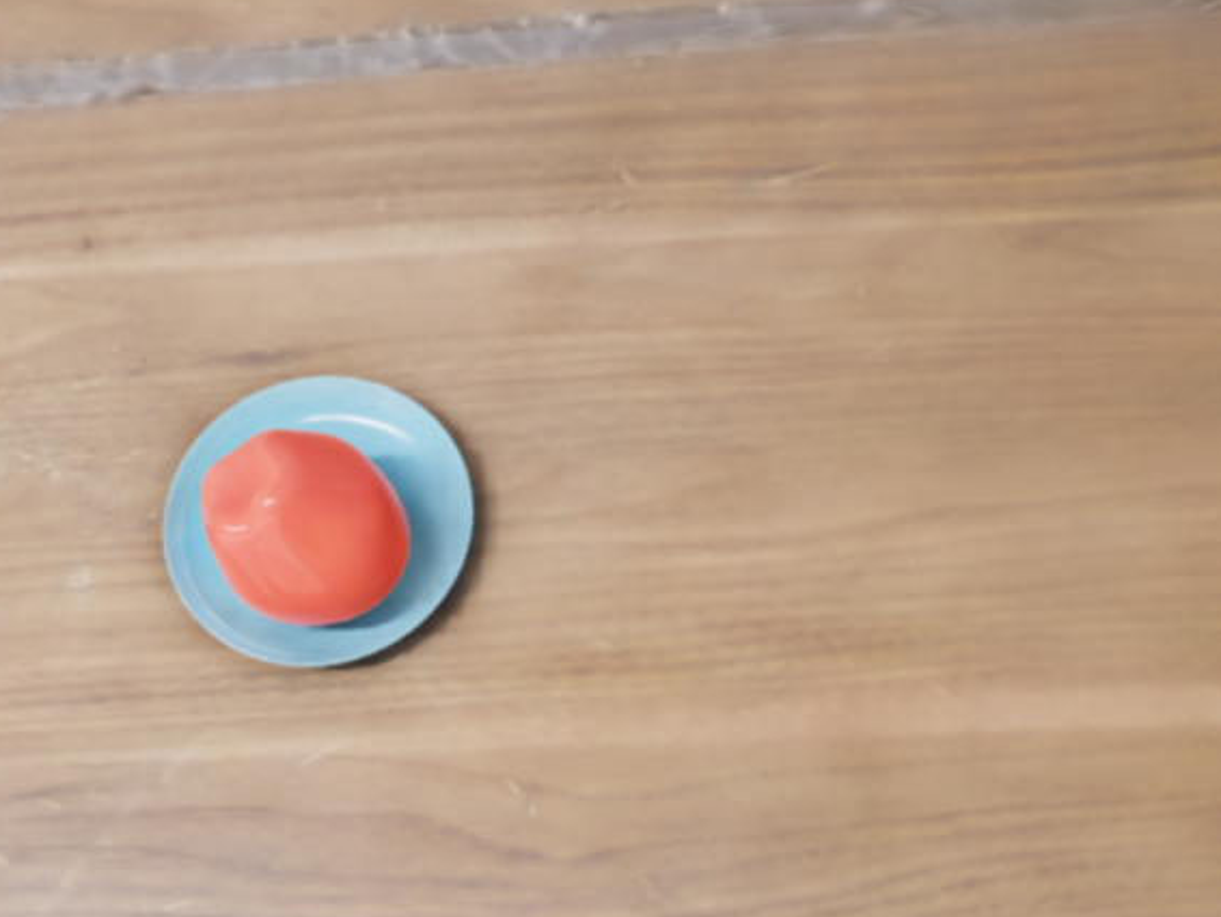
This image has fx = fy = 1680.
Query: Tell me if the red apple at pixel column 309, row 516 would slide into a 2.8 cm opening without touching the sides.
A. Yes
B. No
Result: B. No
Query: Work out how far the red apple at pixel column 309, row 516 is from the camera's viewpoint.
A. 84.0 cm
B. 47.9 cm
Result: B. 47.9 cm
